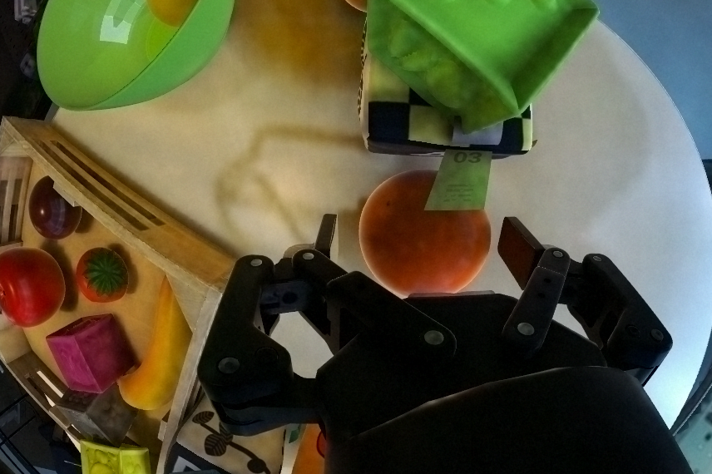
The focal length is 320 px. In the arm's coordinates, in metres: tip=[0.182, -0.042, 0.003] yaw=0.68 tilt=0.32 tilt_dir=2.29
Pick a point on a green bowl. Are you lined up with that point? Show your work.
Green bowl: at (129, 59)
Spot straight below the gripper: (410, 215)
Error right in the picture ≈ -0.217 m
Error up in the picture ≈ 0.119 m
Picture right, in the arm's axes = (cos(yaw), sin(yaw)) = (cos(0.68), sin(0.68)) = (0.778, 0.629)
Picture up, in the arm's axes = (-sin(yaw), cos(yaw)) = (-0.629, 0.778)
Move = error right × picture right + error up × picture up = -0.217 × (0.778, 0.629) + 0.119 × (-0.629, 0.778) = (-0.244, -0.044) m
Target = tip + move = (0.182, -0.042) + (-0.244, -0.044) = (-0.062, -0.086) m
Distance to move = √((-0.244)² + (-0.044)²) = 0.248 m
Lined up (within 0.02 m)? 0.248 ≥ 0.02, so no
